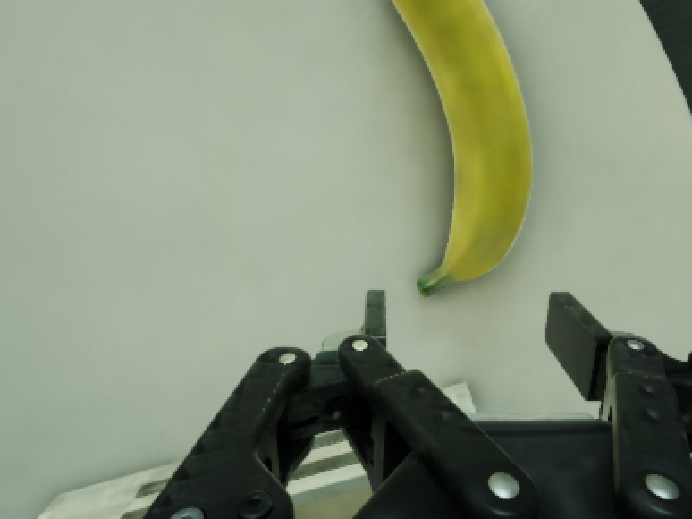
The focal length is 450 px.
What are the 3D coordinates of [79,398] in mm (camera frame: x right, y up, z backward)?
(-161, -84, -303)

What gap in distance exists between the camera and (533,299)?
25.4cm

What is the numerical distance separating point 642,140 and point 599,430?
0.628ft

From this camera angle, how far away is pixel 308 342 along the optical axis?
0.28 m

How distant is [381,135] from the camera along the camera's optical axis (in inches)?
9.08

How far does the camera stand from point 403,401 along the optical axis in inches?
3.64

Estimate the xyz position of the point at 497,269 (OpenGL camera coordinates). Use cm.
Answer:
(8.8, -0.5, -24.9)

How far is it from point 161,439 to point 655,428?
29.8cm

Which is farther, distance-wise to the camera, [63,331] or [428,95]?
[63,331]

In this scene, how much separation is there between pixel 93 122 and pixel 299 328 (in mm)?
153

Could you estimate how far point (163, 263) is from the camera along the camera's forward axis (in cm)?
26.7

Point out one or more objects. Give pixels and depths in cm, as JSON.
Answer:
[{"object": "yellow banana", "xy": [467, 93], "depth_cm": 18.6}]

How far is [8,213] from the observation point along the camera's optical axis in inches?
10.41

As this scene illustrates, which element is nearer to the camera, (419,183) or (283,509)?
(283,509)

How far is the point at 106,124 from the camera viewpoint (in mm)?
242

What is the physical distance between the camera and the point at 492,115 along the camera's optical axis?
0.19 m

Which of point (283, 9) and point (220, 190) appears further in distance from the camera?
point (220, 190)

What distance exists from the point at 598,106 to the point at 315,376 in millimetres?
199
